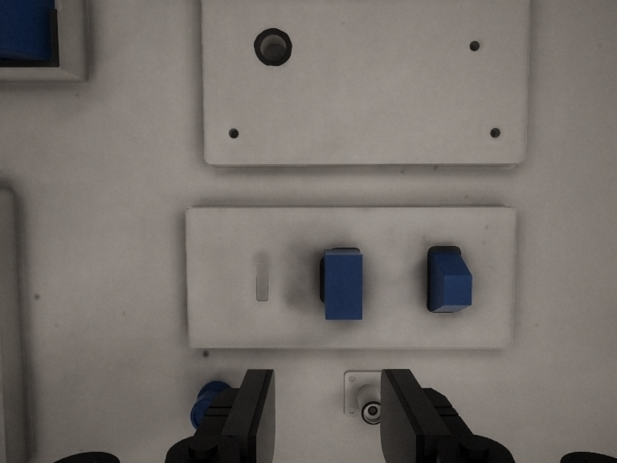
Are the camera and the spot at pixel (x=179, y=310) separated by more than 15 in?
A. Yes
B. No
B
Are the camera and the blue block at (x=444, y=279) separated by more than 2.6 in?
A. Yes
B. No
A
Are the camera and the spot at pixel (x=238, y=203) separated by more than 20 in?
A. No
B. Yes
A
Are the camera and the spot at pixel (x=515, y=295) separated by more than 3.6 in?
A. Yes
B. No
A
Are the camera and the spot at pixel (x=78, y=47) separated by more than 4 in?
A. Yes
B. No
A
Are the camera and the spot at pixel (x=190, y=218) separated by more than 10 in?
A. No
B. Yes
A
